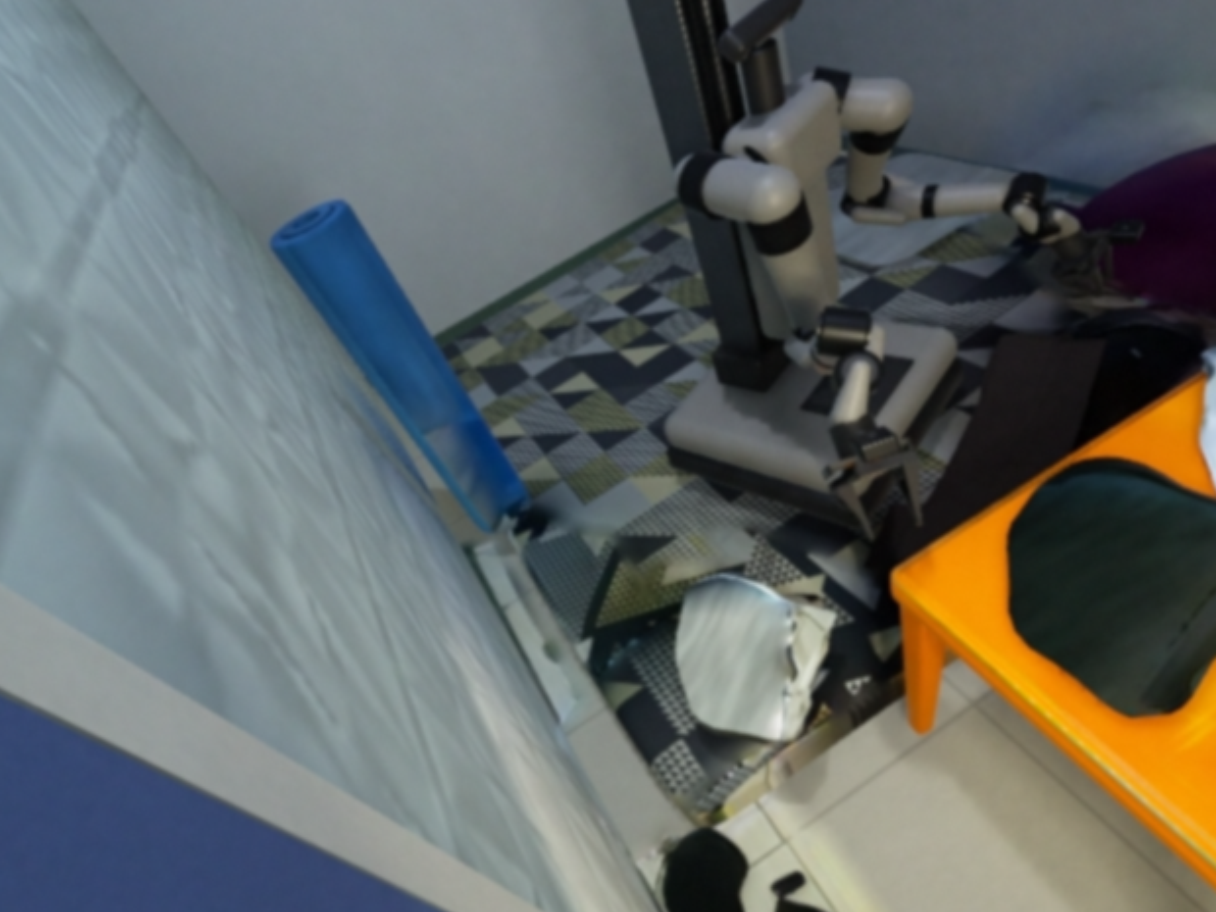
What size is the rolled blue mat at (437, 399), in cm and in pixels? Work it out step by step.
True span ≈ 84.8 cm
Edges: (300, 214), (525, 517)
Apparent span = √((525 − 300)² + (517 − 214)²) = 377 px
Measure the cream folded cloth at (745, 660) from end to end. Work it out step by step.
True span ≈ 26.0 cm
Edges: (729, 729), (764, 586)
Apparent span = √((764 − 729)² + (729 − 586)²) = 147 px
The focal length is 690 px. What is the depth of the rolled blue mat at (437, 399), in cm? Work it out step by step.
Depth = focal length × true span / apparent span = 690 × 84.8 / 377 = 155.2 cm
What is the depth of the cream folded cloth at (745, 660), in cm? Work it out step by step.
Depth = focal length × true span / apparent span = 690 × 26.0 / 147 = 122.0 cm
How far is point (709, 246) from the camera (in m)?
1.333
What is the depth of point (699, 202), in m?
1.079
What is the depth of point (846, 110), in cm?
116.9
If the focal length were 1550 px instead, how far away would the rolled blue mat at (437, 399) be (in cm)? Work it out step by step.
Depth = focal length × true span / apparent span = 1550 × 84.8 / 377 = 348.6 cm
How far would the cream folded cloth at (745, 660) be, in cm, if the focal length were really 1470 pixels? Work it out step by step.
Depth = focal length × true span / apparent span = 1470 × 26.0 / 147 = 260.0 cm
